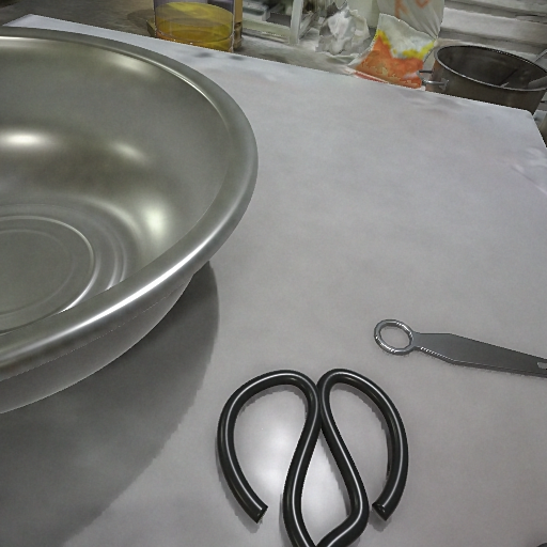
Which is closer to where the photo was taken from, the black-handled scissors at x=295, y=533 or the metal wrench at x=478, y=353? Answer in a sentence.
Out of the black-handled scissors at x=295, y=533 and the metal wrench at x=478, y=353, closest to the camera is the black-handled scissors.
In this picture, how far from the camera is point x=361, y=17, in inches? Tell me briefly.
Point x=361, y=17 appears at a camera distance of 81.2 in.
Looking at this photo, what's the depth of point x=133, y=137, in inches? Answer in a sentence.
Relative to the camera, point x=133, y=137 sits at a depth of 15.2 in.
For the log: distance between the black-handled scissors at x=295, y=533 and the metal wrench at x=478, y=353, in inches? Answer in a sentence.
The estimated distance from the metal wrench at x=478, y=353 to the black-handled scissors at x=295, y=533 is 7.1 in.
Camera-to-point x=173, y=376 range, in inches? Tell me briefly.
The z-distance from the camera to point x=173, y=376 is 11.0 in.
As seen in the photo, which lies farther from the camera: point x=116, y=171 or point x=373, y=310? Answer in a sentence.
Between point x=116, y=171 and point x=373, y=310, the more distant from the lens is point x=116, y=171.
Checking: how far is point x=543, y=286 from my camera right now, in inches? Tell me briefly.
From the lens, point x=543, y=286 is about 14.9 in away.
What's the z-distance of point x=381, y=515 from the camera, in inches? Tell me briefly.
In camera coordinates, point x=381, y=515 has a depth of 8.9 in.
